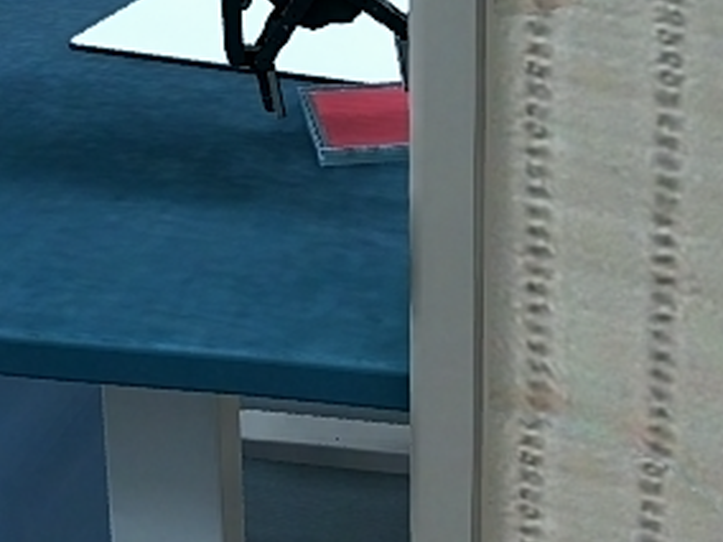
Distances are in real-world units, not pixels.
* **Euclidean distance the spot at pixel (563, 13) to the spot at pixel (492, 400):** 0.22 metres
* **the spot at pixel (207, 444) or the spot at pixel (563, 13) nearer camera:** The spot at pixel (563, 13)
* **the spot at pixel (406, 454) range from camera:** 2.62 metres
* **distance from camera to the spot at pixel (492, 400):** 1.21 metres
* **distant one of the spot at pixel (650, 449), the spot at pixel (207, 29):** The spot at pixel (207, 29)
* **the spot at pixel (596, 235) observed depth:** 1.16 metres
